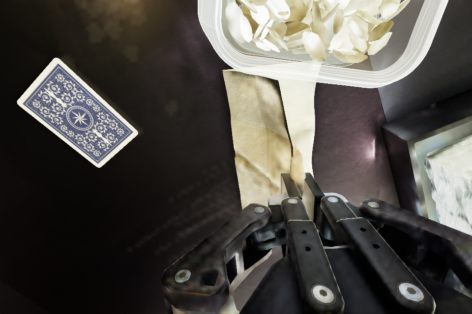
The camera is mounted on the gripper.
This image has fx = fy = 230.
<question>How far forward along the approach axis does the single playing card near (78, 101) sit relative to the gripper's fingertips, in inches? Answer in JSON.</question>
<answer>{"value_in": 3}</answer>
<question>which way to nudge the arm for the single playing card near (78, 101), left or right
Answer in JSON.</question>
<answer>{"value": "left"}</answer>
